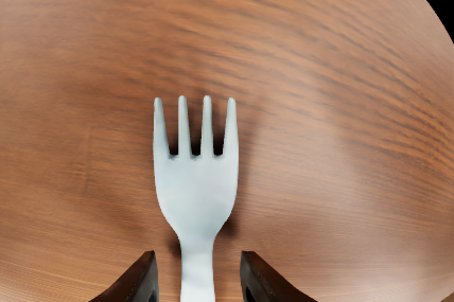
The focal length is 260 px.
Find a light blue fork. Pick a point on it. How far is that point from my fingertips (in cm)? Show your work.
Where the fingertips would meet: at (201, 263), depth ≈ 10.1 cm
Light blue fork: at (182, 181), depth ≈ 7.9 cm
Forward = object depth − fingertip depth = 7.9 − 10.1 = -2.2 cm
Right of the fingertips ≈ -0.5 cm
Down from the fingertips ≈ -3.3 cm
Straight-line distance = √(forward² + right² + down²) = √((-2.2)² + (-0.5)² + (-3.3)²) = 4.0 cm
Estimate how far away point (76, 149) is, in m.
0.074
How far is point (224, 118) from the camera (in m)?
0.068
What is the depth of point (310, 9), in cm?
4.8
